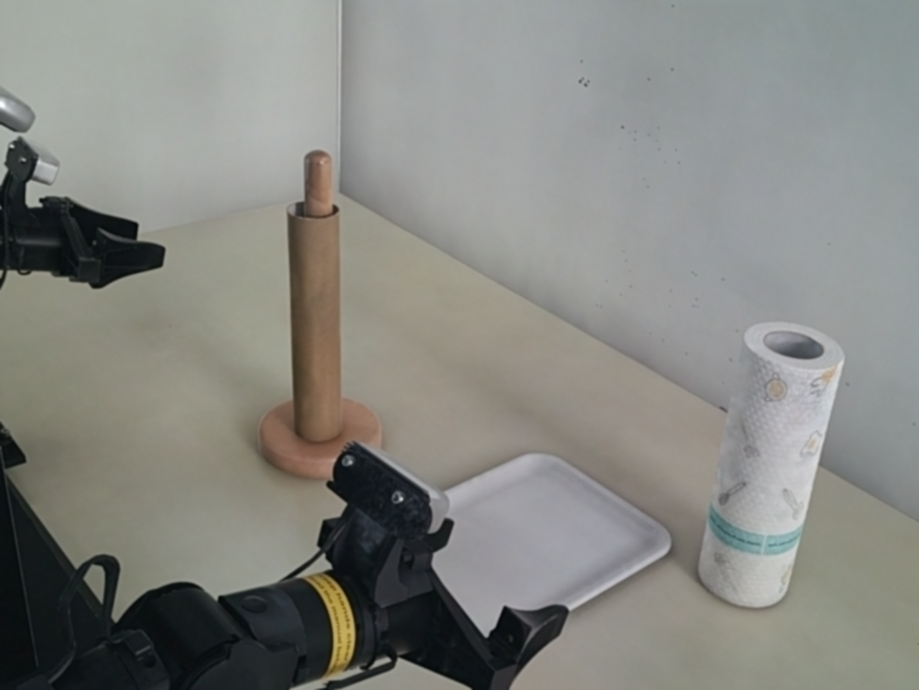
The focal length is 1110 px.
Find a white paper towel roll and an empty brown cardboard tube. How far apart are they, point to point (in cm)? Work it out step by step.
White paper towel roll: pixel (744, 540), depth: about 95.9 cm
Empty brown cardboard tube: pixel (316, 269), depth: about 105.3 cm
Gap in the image plane: about 45.1 cm
Depth gap = 105.3 - 95.9 = 9.4 cm
Total distance = sqrt(gap in the image plane^2 + depth gap^2) = sqrt(45.1^2 + 9.4^2) = 46.1 cm
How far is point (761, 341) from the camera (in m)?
0.912
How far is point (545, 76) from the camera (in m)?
1.380
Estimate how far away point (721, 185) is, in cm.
120.7
